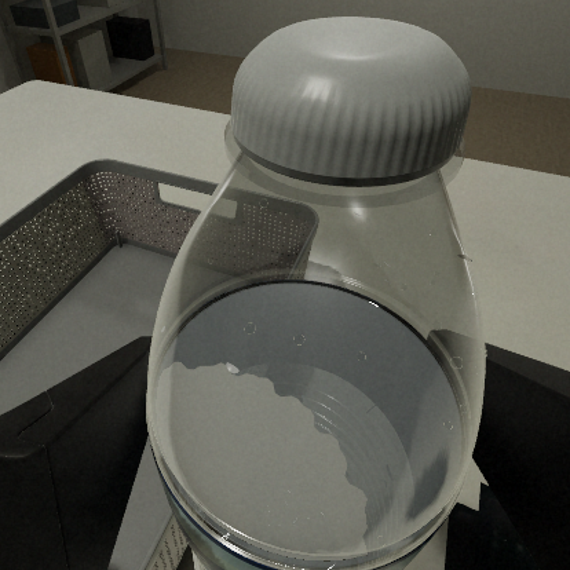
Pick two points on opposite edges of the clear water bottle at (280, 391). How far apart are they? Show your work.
Real size ≈ 5.0 cm
Endpoints: (147, 382), (481, 407)
Size in the image = √((481 - 147)² + (407 - 382)²) = 335 px
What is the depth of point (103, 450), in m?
0.07
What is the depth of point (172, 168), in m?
0.73
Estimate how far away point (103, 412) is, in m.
0.07
